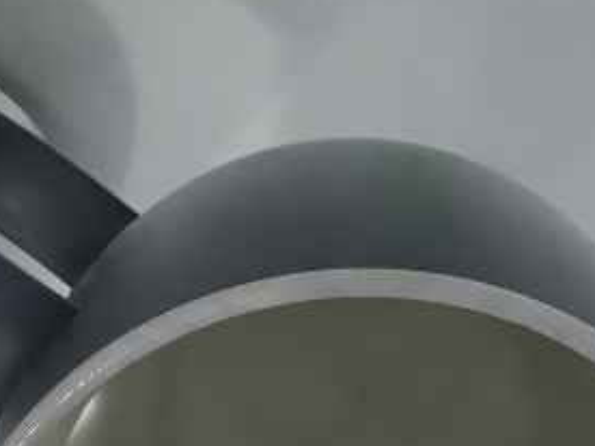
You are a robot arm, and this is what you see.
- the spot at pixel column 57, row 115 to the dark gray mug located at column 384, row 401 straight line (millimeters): 180
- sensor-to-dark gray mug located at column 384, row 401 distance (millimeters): 110
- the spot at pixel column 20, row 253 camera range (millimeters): 227
